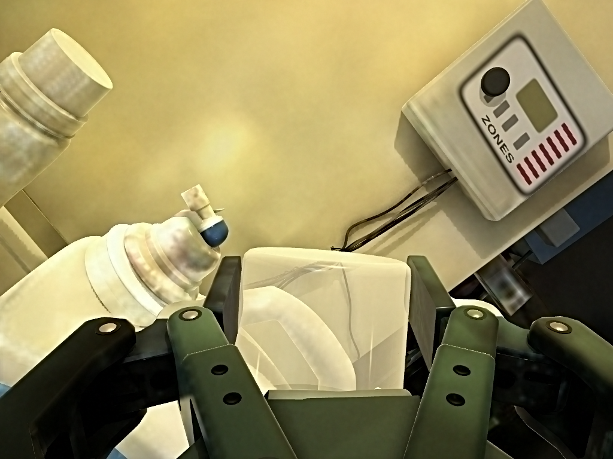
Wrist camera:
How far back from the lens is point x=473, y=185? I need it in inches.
22.6
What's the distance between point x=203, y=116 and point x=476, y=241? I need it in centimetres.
41.2
